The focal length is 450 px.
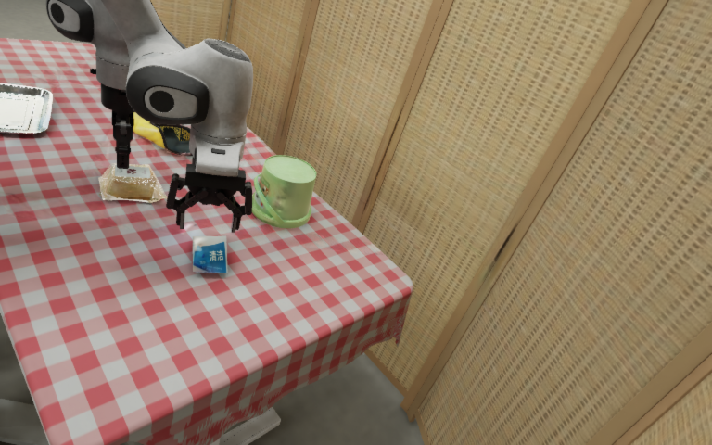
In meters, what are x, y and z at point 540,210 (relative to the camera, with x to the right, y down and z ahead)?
(0.447, -0.028, 1.081)

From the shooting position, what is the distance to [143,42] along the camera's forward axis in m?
0.692

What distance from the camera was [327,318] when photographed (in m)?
0.852

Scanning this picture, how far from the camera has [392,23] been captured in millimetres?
1298

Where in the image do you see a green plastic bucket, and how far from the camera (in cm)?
[280,184], 98.5 cm

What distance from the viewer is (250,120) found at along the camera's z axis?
191.8 centimetres

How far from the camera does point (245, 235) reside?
977mm

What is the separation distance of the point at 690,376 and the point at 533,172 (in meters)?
0.535

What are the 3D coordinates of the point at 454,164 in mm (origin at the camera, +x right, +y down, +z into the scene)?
(275, -161, 1247)

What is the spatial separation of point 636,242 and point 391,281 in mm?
483

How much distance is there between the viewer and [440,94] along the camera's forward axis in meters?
1.233

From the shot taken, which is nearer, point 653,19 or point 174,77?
point 174,77

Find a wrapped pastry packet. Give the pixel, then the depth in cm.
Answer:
(116, 183), 92.6 cm

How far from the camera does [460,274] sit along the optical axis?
4.298 ft

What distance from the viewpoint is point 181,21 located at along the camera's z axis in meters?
1.756

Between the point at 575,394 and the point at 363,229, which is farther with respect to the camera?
the point at 363,229

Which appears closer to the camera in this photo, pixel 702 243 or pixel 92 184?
pixel 702 243

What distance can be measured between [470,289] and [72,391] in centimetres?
98.9

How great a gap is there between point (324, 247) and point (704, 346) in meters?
0.711
